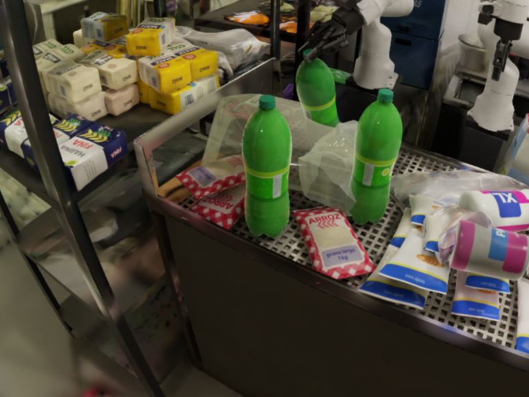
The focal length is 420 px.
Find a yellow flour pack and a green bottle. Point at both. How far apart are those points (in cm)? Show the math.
Yellow flour pack: pixel (160, 33), depth ≈ 108.2 cm
Green bottle: pixel (314, 85), depth ≈ 104.7 cm
Offset across the image ≈ 44.8 cm
Depth offset = 108.2 - 104.7 = 3.5 cm
Total distance = sqrt(offset across the image^2 + depth offset^2) = sqrt(44.8^2 + 3.5^2) = 44.9 cm
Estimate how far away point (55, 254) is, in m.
1.223
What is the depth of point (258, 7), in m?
1.905
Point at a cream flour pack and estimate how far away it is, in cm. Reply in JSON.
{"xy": [119, 74], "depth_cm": 104.2}
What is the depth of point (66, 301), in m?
1.574
